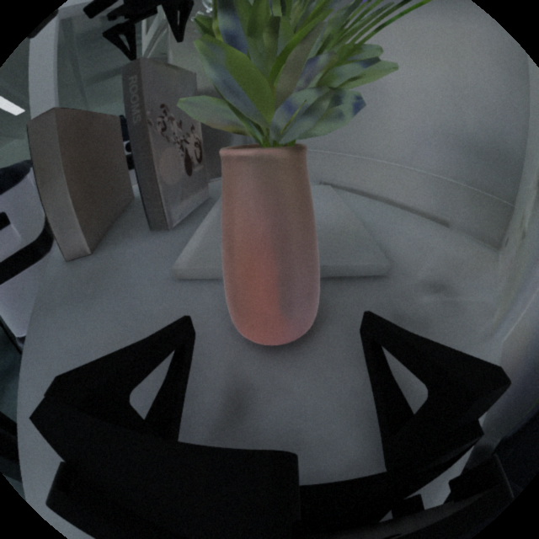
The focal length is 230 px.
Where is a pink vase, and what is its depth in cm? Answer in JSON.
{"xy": [270, 237], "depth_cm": 10.9}
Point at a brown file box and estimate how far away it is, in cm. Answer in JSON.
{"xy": [77, 142], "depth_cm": 23.3}
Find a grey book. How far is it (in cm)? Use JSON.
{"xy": [166, 141], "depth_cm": 28.4}
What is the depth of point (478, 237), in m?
0.267
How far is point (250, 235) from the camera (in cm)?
10.9
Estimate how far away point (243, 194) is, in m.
0.101
